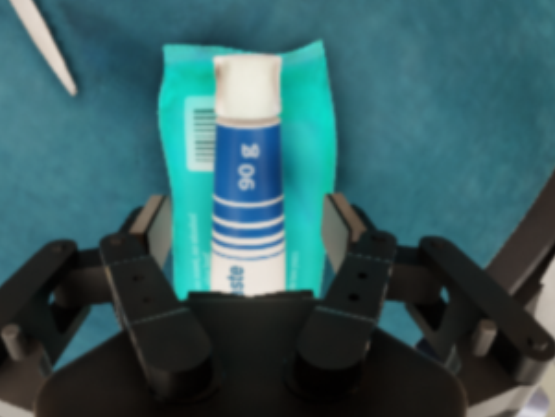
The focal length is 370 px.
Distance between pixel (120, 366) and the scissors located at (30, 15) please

roughly 22.5 cm

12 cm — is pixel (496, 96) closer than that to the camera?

no

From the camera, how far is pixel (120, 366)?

roughly 6.2 cm

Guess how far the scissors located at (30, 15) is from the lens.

roughly 17.2 cm

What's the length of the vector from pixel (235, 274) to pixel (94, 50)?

roughly 16.0 cm

